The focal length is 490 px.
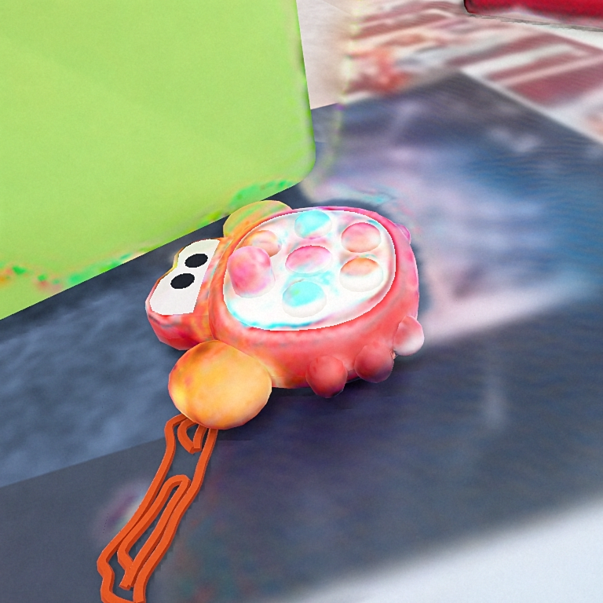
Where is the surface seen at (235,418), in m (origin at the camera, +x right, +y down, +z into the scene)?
(-0.019, 0.034, 0.142)

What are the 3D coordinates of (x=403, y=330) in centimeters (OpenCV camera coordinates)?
(3.1, 0.9, 15.1)

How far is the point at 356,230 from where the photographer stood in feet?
0.571

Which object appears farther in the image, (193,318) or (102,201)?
(102,201)

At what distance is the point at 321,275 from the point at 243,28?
0.334ft

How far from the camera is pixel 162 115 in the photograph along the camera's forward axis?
0.619 feet

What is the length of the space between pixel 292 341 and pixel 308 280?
0.028m

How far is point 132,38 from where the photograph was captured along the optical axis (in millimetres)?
170

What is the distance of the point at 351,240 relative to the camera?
0.568 ft

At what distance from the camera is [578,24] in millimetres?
404

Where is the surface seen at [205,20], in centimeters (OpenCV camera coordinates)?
(-3.5, -10.3, 17.9)

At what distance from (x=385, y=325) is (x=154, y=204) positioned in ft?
0.376

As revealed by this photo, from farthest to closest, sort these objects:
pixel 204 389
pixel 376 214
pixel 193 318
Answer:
pixel 376 214, pixel 193 318, pixel 204 389

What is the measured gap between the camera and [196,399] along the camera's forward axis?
0.143 metres

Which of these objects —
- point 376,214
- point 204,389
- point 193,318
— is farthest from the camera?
point 376,214

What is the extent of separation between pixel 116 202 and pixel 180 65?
0.191 feet

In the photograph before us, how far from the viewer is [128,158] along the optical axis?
0.625ft

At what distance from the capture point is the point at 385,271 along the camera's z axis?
0.164m

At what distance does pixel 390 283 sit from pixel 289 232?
5.0 cm

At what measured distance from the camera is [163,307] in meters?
0.172

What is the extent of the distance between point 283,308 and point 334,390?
3.1cm

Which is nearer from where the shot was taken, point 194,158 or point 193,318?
point 193,318

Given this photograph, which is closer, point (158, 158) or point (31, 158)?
point (31, 158)
